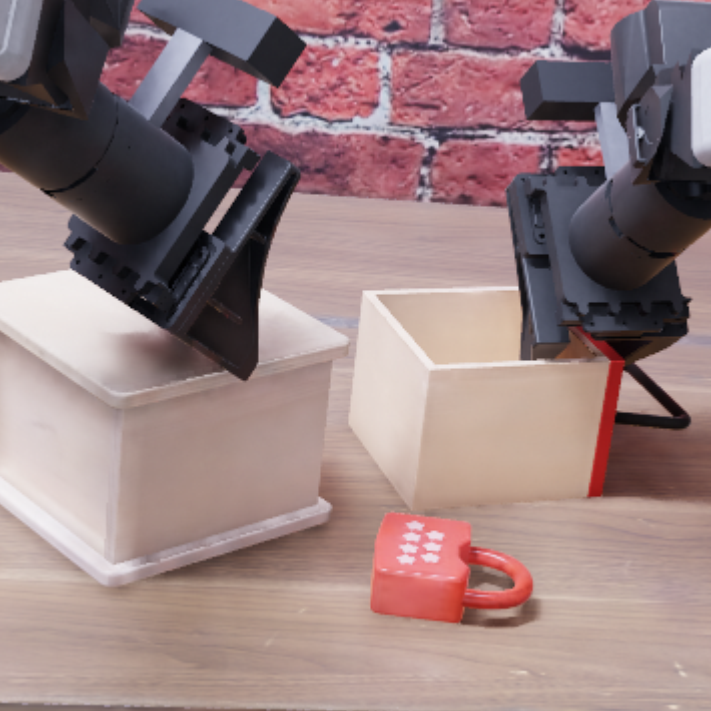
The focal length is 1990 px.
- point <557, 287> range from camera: 1108 mm
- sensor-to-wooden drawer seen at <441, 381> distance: 1103 mm
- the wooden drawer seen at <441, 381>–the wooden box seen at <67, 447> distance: 209 mm
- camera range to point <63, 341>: 1027 mm
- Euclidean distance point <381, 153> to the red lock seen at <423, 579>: 661 mm
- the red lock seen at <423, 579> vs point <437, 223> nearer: the red lock seen at <423, 579>
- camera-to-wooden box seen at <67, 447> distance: 1040 mm
